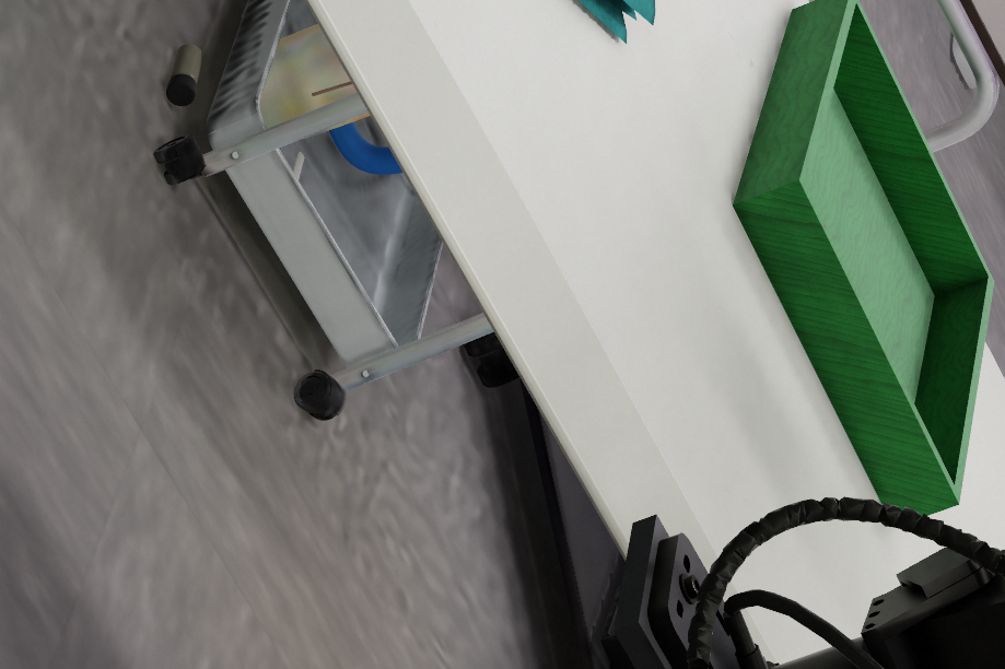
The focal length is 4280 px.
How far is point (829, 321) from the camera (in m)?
2.267
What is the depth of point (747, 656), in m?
1.880
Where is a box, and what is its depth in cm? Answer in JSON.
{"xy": [840, 188], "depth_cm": 244.8}
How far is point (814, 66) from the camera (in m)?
2.396
